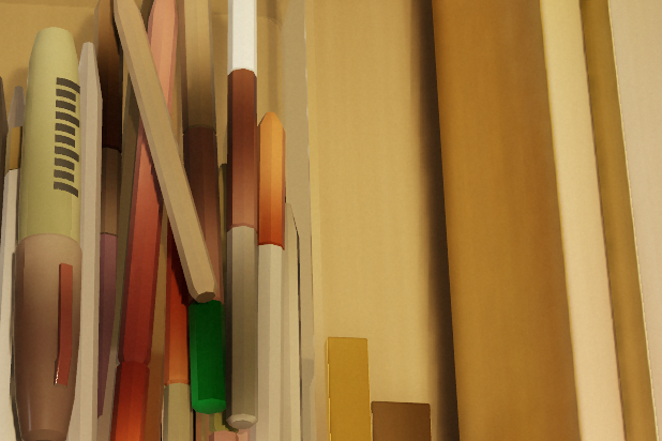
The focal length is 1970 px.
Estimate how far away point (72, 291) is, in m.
0.582
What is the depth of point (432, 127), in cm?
69.5
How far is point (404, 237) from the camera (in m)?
0.674
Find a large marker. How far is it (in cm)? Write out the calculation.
Location: (62, 187)
Opposite edges: (22, 135), (81, 136)
Span in pixels = sqrt((81 - 22)**2 + (136 - 135)**2) = 59 px
True span ~ 1.8 cm
Distance from the camera = focal length * true span / span in pixels = 1970 * 1.8 / 59 = 60.1 cm
